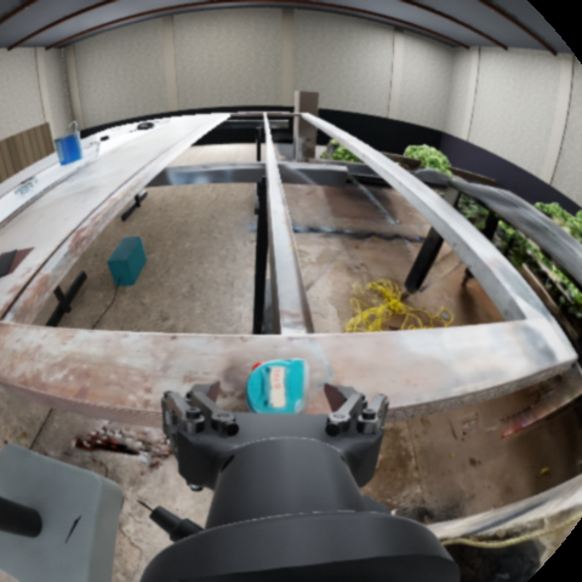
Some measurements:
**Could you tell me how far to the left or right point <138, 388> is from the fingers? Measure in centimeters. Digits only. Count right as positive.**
-13.5

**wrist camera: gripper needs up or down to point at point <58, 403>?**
down

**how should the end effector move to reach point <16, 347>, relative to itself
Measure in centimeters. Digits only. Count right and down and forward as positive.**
-35.2, -0.2, +4.9

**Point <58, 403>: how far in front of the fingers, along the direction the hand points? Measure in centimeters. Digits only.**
2.3

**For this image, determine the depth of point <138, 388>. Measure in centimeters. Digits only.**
25.6

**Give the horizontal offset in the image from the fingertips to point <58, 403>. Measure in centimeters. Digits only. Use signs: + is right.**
-24.6

